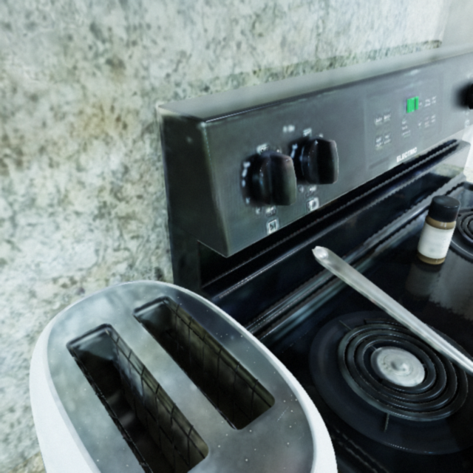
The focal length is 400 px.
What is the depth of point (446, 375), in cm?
46.8
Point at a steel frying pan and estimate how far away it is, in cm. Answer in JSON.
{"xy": [342, 270], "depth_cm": 47.5}
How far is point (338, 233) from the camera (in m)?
0.591
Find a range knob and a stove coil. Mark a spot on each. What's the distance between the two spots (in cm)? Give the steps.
Range knob: at (322, 150), depth ~ 42.5 cm
Stove coil: at (399, 368), depth ~ 46.3 cm
Offset across the image ~ 26.1 cm
Depth offset = 46.3 - 42.5 = 3.8 cm
Distance = sqrt(offset across the image**2 + depth offset**2) = sqrt(26.1**2 + 3.8**2) = 26.4 cm
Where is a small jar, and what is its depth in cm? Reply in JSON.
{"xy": [434, 232], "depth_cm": 62.9}
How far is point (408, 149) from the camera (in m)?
0.609
